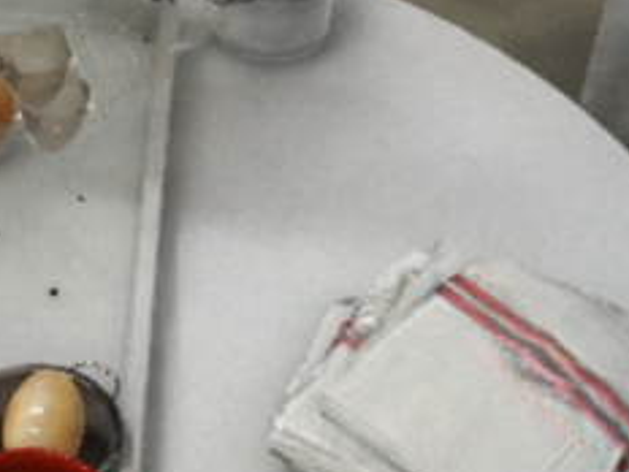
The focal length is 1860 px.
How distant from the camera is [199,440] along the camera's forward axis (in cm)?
111.1

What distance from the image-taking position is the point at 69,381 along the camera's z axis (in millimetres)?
1063

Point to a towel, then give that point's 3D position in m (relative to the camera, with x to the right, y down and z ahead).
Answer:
[456, 356], at (0.081, 0.069, 1.065)

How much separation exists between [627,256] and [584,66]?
4.410 ft

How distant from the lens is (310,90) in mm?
1351

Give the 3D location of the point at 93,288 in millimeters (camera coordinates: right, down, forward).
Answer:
(-141, 34, 1183)

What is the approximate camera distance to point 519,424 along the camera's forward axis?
1.05m

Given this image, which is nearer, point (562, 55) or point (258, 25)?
point (258, 25)

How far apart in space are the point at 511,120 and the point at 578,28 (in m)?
1.32

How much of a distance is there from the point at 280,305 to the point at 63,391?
0.630 feet

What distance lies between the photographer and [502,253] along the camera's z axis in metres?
1.25

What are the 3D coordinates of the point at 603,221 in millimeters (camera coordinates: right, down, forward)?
(198, -10, 1282)

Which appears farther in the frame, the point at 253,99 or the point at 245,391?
the point at 253,99

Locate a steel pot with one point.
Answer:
(299, 25)

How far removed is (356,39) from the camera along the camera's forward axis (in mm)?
1399

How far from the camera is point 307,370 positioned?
1121mm

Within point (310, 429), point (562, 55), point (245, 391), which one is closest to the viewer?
point (310, 429)

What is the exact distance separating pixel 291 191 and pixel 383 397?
0.26m

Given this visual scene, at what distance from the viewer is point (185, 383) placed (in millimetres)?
1141
